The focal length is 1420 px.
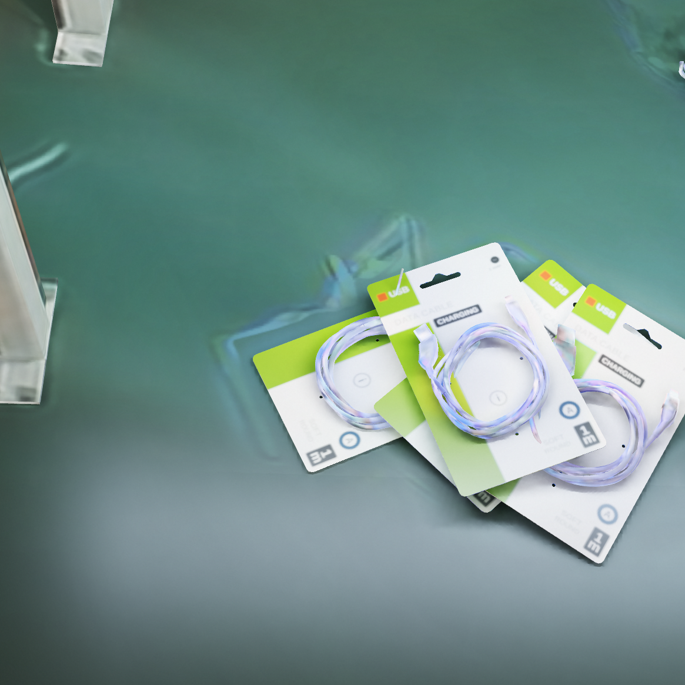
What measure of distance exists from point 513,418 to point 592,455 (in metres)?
0.060

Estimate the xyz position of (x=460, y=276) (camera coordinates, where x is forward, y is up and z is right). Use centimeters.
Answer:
(97.6, 4.5, 8.1)

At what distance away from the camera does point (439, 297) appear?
0.967m

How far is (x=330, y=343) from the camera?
37.47 inches

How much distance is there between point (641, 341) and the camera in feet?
3.143

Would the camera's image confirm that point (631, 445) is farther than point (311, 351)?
No

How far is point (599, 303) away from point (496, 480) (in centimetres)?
16.3

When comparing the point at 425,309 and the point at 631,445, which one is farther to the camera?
the point at 425,309

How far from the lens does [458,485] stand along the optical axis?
0.880 m

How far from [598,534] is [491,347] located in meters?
0.143

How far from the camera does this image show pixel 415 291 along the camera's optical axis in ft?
3.188

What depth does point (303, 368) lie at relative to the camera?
95.5cm

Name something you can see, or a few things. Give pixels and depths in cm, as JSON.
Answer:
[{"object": "carded purple cable", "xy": [488, 291], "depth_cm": 96.6}]

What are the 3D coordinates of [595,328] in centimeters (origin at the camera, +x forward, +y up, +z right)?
(95.7, 0.9, 17.1)

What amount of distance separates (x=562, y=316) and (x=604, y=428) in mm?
92

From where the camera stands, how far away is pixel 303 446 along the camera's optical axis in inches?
36.21

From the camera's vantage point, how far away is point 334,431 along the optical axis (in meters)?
0.926
